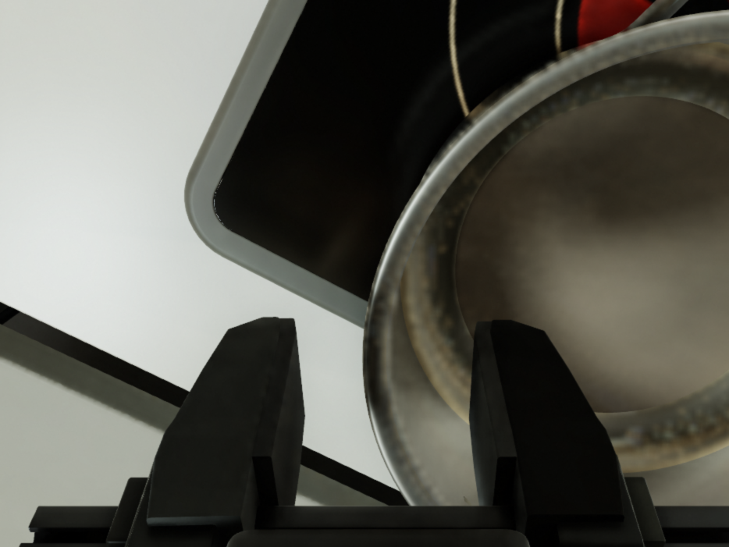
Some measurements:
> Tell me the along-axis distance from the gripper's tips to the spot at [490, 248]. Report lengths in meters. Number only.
0.048
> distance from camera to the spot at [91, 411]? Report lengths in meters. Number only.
0.348
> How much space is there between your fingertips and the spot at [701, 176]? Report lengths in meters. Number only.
0.090
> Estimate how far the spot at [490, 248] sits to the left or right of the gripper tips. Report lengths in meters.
0.025 right
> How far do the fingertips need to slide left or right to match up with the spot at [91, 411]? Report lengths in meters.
0.142 left
